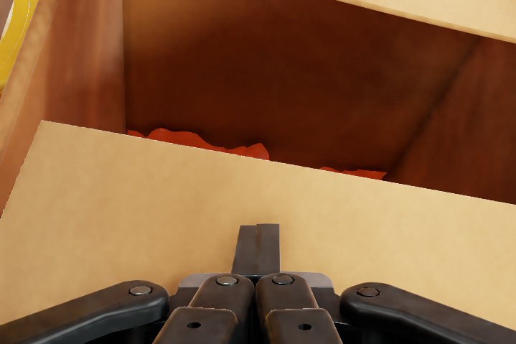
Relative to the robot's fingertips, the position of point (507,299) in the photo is lower.
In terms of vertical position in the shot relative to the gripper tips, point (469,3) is further up.
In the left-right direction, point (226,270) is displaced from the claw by 1.0 centimeters to the left.
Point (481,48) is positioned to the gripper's right.
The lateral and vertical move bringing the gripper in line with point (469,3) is 8.8 centimeters to the right and 7.6 centimeters up.
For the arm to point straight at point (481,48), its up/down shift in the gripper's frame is 5.0 centimeters up.
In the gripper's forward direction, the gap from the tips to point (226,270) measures 0.5 centimeters.
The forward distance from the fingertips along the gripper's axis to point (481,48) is 24.6 centimeters.
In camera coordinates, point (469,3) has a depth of 27.3 centimeters.
